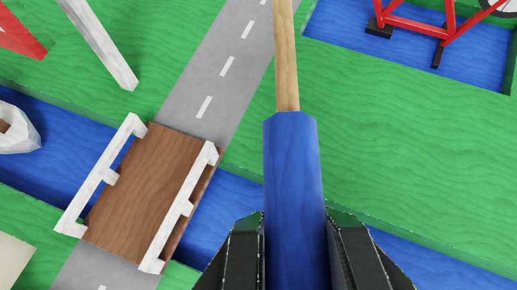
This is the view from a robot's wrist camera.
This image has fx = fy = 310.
[request] Along the hand's own axes, what displacement gets it to the bicycle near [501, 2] in millimetres? Use signs: + is right and down and forward.
[reply] +148, -71, +146
[request] in gripper frame, up/down to the signal in millimetres? Count down as positive.
[reply] -59
[request] How far are you from the yacht? Measure from the fingertips. Measure in millimetres.
[reply] 235
[request] Along the gripper's pointing direction, how far is the fingertip plane from the signal in millimetres?
[reply] 51
[request] Determine whether the signal is positioned to the right of the gripper in the frame.
[reply] No.
